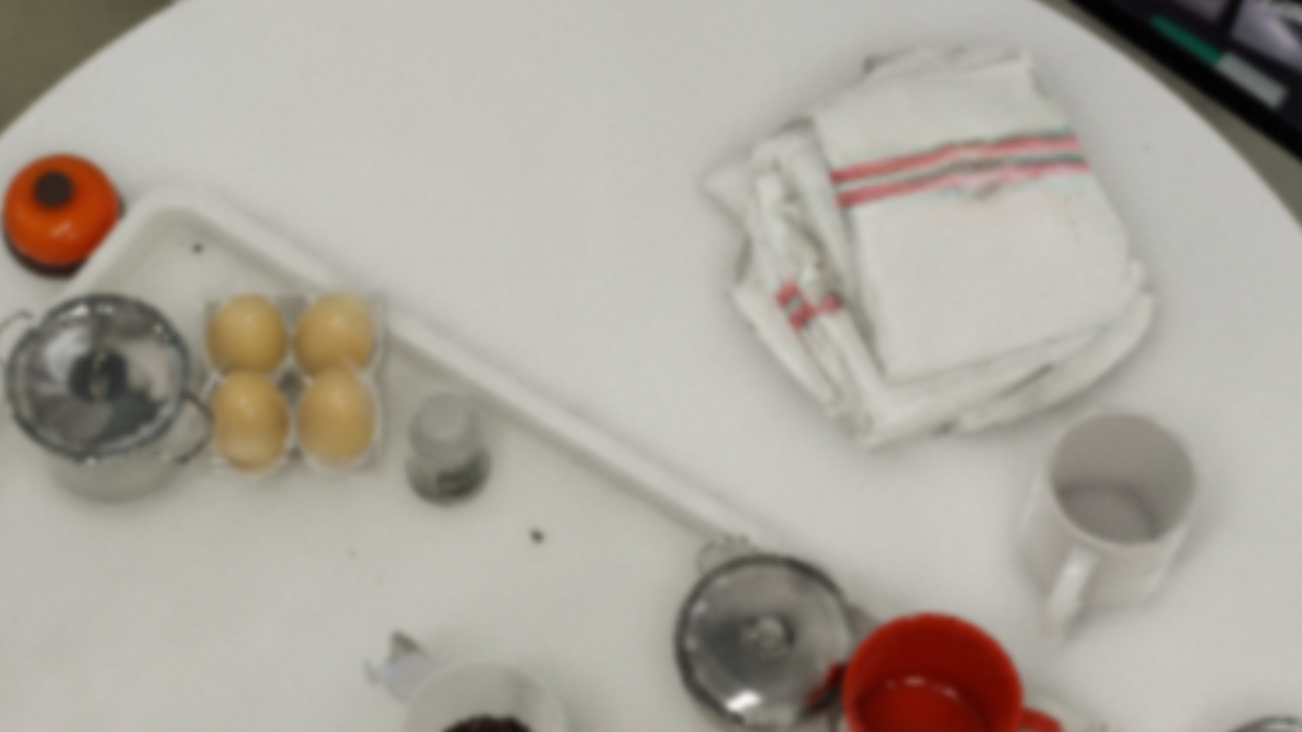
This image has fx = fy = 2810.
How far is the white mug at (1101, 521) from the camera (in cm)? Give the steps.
Real size ~ 13.2 cm
Opposite edges: (1042, 640), (1154, 415)
Size in the image = sqrt((1154 - 1042)**2 + (640 - 415)**2) = 251 px
Distance = focal length * real size / size in the image = 2810 * 13.2 / 251 = 147.8 cm
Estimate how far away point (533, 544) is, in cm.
152.9
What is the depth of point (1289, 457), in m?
1.561
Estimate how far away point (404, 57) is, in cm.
166.2
